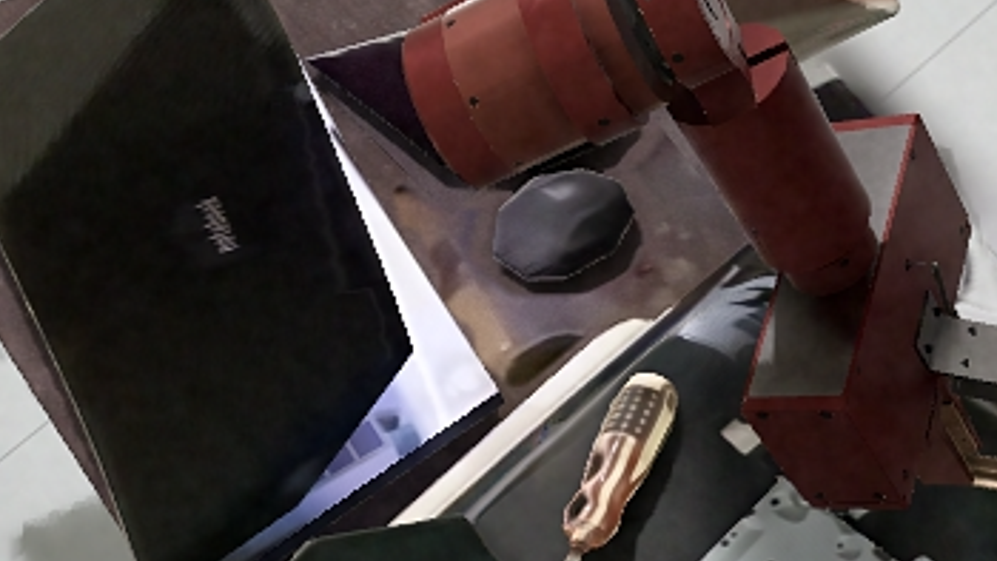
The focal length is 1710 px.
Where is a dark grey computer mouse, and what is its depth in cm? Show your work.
Pixel: (554, 206)
Endpoints: (495, 223), (629, 223)
Size in pixels = 629 - 495 = 134 px
True size: about 9.6 cm
Depth = focal length * true size / size in pixels = 1710 * 9.6 / 134 = 122.5 cm
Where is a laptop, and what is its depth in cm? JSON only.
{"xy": [286, 331], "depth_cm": 102.0}
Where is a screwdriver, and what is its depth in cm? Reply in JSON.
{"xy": [605, 474], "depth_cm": 87.8}
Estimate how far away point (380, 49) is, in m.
1.282
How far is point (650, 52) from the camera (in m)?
0.555
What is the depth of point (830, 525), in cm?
86.2
